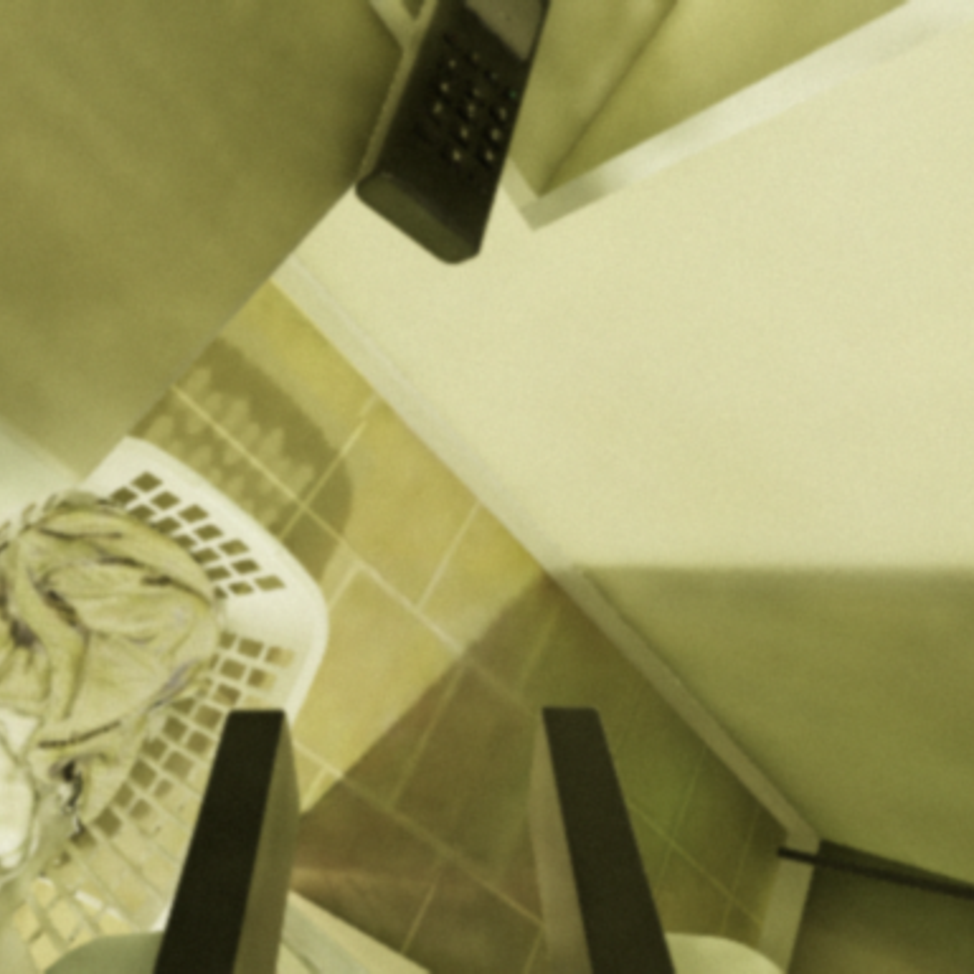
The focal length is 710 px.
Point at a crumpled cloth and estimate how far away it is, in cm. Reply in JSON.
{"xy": [148, 632], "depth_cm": 89.0}
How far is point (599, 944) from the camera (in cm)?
6.3
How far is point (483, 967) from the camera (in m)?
1.306
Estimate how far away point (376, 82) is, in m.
0.284
